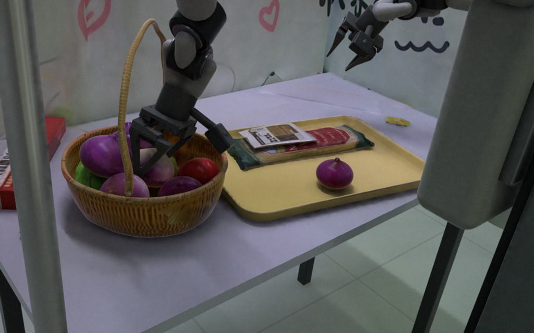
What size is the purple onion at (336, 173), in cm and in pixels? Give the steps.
Real span ≈ 6.7 cm
Edges: (317, 178), (352, 170)
Apparent span = √((352 - 317)² + (178 - 170)²) = 36 px
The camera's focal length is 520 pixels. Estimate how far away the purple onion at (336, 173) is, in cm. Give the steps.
Distance from the camera = focal length · real span / apparent span = 520 · 6.7 / 36 = 96.8 cm
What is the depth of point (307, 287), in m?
1.838
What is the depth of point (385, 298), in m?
1.832
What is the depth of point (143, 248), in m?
0.772
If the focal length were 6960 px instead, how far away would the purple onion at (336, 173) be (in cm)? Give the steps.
Distance from the camera = focal length · real span / apparent span = 6960 · 6.7 / 36 = 1295.3 cm
